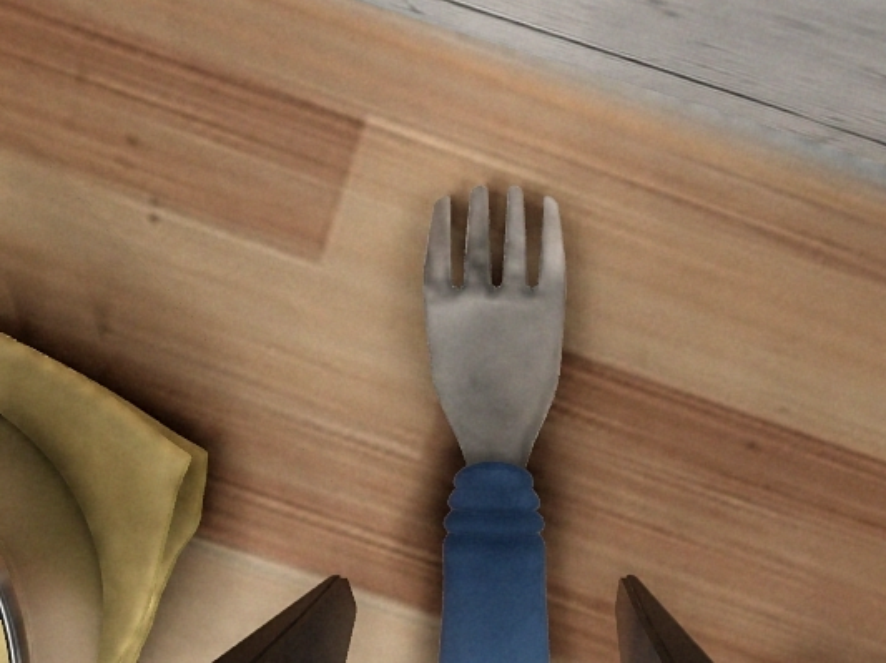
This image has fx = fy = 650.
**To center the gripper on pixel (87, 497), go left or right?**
Left.

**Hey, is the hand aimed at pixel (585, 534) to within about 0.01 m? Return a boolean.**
False

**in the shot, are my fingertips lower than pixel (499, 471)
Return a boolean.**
True.

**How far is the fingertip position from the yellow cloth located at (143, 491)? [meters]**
0.066 m.

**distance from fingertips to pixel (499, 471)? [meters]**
0.021 m.

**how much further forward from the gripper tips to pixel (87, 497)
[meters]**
0.014 m.

